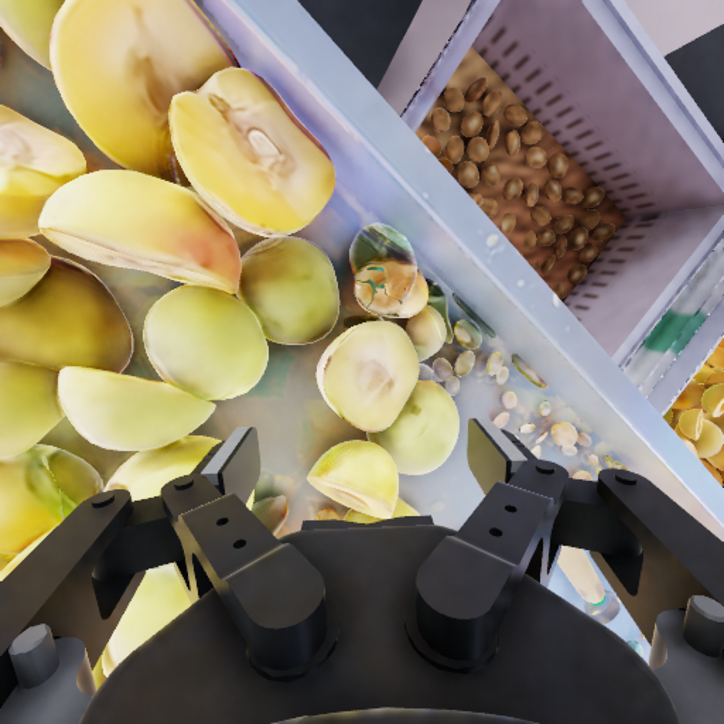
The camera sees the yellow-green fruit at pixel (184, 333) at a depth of 0.155 metres.
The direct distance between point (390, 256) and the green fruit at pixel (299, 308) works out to 0.058 metres.
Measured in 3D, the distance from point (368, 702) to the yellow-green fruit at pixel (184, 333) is 0.144 metres.
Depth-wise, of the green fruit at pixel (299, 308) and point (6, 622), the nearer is point (6, 622).
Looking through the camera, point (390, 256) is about 0.188 metres away.
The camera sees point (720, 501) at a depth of 0.228 metres.
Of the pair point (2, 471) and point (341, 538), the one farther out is point (2, 471).
